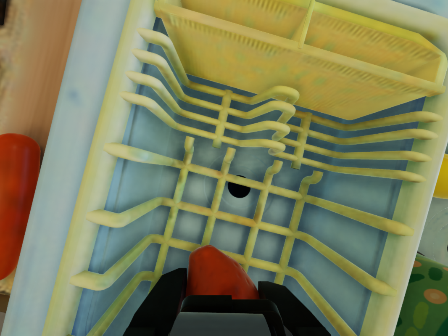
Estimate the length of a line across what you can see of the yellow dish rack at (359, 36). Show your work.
Physical span ≈ 12.8 cm
Opposite edges: (93, 135), (425, 223)
Apparent span = √((425 − 93)² + (223 − 135)²) = 343 px
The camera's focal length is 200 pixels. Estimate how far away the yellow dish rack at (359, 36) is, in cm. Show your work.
Depth = focal length × physical span ÷ apparent span = 200 × 12.8 ÷ 343 = 7.5 cm
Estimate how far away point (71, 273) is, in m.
0.072
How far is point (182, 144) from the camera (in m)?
0.132
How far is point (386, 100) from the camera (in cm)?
8.7
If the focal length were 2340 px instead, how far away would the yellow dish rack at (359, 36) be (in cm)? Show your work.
Depth = focal length × physical span ÷ apparent span = 2340 × 12.8 ÷ 343 = 87.3 cm
